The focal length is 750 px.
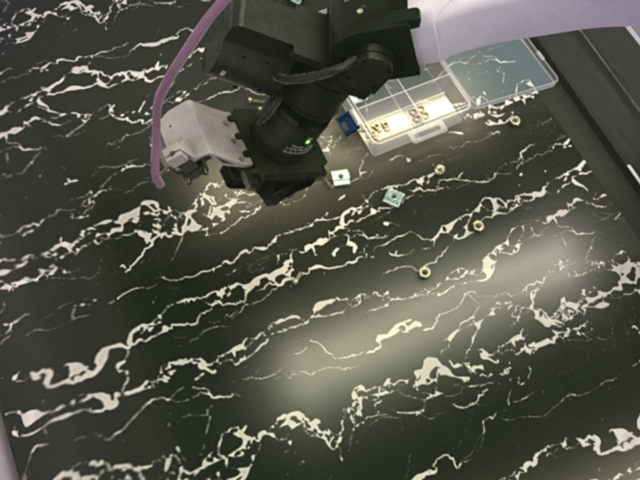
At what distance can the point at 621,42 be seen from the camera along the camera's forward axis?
38.74 inches

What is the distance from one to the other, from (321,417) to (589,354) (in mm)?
292

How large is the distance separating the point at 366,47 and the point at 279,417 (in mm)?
389

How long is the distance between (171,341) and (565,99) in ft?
1.891

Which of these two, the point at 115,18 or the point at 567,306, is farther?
the point at 115,18

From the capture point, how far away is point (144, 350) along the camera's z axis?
0.779 meters

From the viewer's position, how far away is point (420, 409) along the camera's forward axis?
76.6 centimetres

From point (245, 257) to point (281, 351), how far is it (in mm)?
115

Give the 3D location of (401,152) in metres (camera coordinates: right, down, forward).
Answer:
(0.098, -0.105, 0.902)

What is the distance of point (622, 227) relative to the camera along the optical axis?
871 millimetres

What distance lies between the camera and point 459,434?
75.7cm

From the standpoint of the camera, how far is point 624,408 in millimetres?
777

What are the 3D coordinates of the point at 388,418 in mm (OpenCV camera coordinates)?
(69, 180, 760)

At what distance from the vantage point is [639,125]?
932 mm

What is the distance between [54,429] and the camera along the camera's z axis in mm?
739

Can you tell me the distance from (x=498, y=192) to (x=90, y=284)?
0.474 metres

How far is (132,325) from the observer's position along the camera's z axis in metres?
0.790

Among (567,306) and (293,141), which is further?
(567,306)

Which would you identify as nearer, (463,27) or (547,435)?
(463,27)

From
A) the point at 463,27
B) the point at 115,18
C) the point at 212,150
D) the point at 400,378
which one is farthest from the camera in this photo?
the point at 115,18

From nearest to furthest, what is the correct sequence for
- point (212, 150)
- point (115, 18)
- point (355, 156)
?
point (212, 150)
point (355, 156)
point (115, 18)

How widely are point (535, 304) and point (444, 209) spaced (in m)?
0.147

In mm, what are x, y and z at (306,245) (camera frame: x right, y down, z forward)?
(-15, 6, 841)
